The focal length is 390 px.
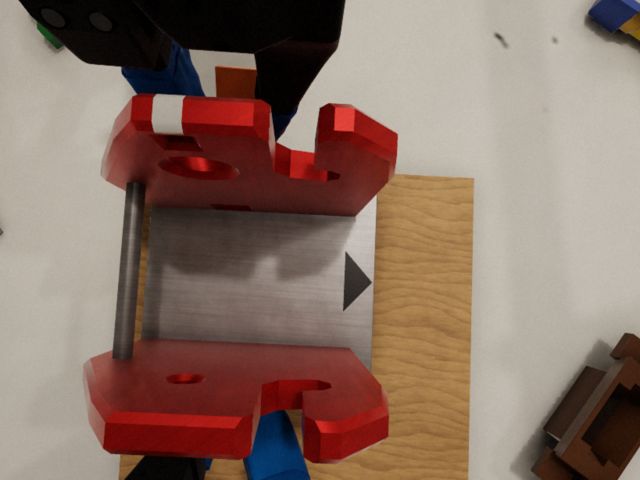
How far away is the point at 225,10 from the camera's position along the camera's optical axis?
7.6cm

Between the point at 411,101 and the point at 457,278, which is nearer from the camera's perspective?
the point at 457,278

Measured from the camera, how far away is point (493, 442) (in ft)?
0.651

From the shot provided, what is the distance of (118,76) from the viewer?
0.206 m

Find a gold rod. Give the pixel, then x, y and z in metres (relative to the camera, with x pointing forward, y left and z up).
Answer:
(635, 4), at (0.211, -0.160, 0.119)

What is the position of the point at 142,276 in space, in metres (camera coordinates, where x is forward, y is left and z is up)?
(0.166, 0.079, -0.016)

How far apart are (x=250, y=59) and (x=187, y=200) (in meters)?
0.105

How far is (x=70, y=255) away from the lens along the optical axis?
19.4 centimetres

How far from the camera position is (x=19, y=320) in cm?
18.8

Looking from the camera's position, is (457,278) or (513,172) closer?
(457,278)

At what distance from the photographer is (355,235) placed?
0.553 ft

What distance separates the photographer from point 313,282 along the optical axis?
0.165 meters

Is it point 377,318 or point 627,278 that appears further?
point 627,278

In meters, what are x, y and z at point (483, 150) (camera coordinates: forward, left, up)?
(0.215, -0.087, 0.048)

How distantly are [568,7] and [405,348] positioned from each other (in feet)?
0.690

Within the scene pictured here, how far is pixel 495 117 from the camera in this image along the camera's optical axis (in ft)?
0.713

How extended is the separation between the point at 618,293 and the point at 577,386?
0.054m

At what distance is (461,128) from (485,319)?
102 mm
